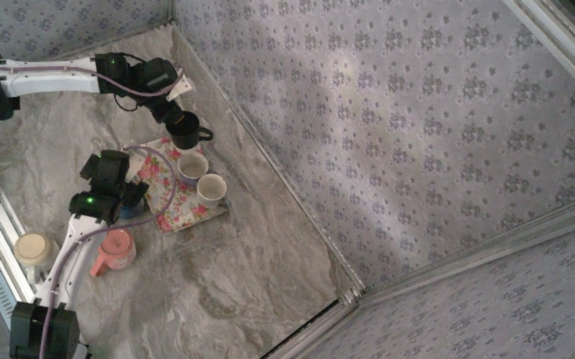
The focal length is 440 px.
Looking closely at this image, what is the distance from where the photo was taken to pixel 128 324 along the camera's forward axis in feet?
3.749

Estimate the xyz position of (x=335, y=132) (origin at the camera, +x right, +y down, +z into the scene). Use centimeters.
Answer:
(12.3, -12.1, 113.2)

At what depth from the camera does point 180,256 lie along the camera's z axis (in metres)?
1.246

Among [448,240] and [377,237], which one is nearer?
[448,240]

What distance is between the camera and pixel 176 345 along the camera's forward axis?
1.151 metres

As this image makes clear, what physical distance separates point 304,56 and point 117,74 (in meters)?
0.439

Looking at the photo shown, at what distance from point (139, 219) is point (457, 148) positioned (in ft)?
2.868

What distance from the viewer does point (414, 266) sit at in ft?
3.692

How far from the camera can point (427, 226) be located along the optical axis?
1013 millimetres

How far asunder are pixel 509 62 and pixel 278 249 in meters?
0.844

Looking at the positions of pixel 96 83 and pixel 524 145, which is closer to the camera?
pixel 524 145

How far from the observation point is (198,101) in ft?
4.807

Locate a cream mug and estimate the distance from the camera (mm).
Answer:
(38, 252), 1071 mm

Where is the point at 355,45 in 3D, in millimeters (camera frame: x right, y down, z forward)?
(143, -283, 929)

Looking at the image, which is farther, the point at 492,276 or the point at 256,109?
the point at 256,109

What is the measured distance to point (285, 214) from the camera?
137.8cm

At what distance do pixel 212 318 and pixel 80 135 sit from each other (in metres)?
0.665

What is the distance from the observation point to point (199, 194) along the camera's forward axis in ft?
4.049

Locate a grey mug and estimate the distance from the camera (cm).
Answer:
[214, 190], 132.5 cm
